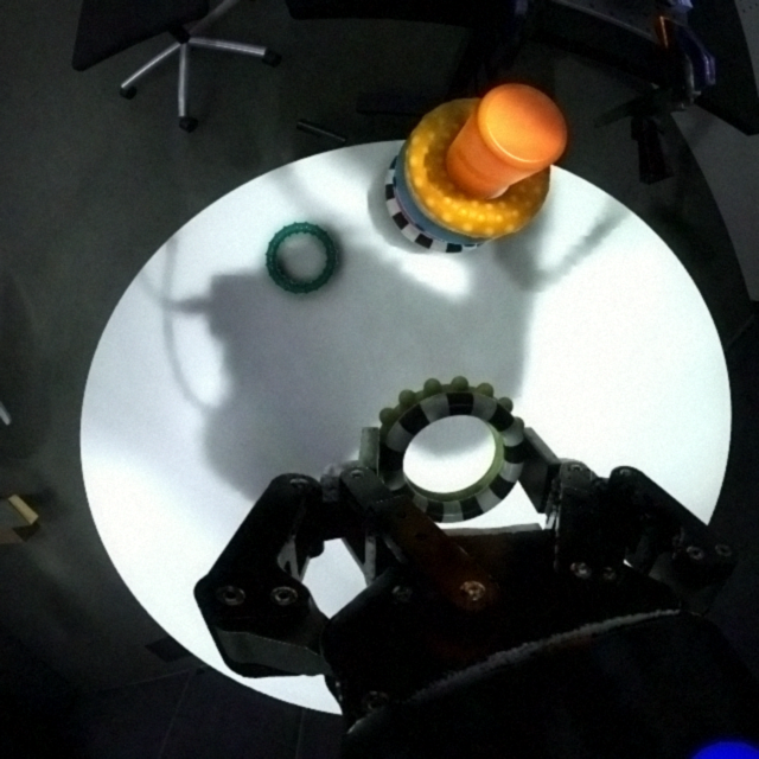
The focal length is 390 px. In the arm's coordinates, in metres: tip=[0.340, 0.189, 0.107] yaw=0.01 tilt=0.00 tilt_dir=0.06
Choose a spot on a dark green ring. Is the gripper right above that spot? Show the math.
Dark green ring: pixel (270, 250)
Going straight down, the gripper lands at: (412, 354)
Gap right in the picture ≈ -0.122 m
Gap up in the picture ≈ 0.091 m
Picture right, in the arm's axes = (cos(yaw), sin(yaw)) = (cos(0.01), sin(0.01)) = (1.000, 0.010)
Picture up, in the arm's axes = (-sin(yaw), cos(yaw)) = (-0.010, 1.000)
Move = gap right × picture right + gap up × picture up = -0.122 × (1.000, 0.010) + 0.091 × (-0.010, 1.000) = (-0.123, 0.090) m
Target = tip + move = (0.340, 0.189) + (-0.123, 0.090) = (0.217, 0.279) m
Distance to move = √((-0.123)² + 0.090²) = 0.152 m
Lined up (within 0.02 m)? 0.152 ≥ 0.02, so no
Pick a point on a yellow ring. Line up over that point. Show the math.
Yellow ring: pixel (425, 185)
Going straight down, the gripper lands at: (412, 354)
Gap right in the picture ≈ -0.008 m (measured parallel to the ground, though from here the point appears right of the landing spot)
Gap up in the picture ≈ 0.122 m
Picture right, in the arm's axes = (cos(yaw), sin(yaw)) = (cos(0.01), sin(0.01)) = (1.000, 0.010)
Picture up, in the arm's axes = (-sin(yaw), cos(yaw)) = (-0.010, 1.000)
Move = gap right × picture right + gap up × picture up = -0.008 × (1.000, 0.010) + 0.122 × (-0.010, 1.000) = (-0.009, 0.122) m
Target = tip + move = (0.340, 0.189) + (-0.009, 0.122) = (0.331, 0.311) m
Distance to move = √((-0.009)² + 0.122²) = 0.122 m
Lined up before moving (within 0.02 m)? 0.122 ≥ 0.02, so no
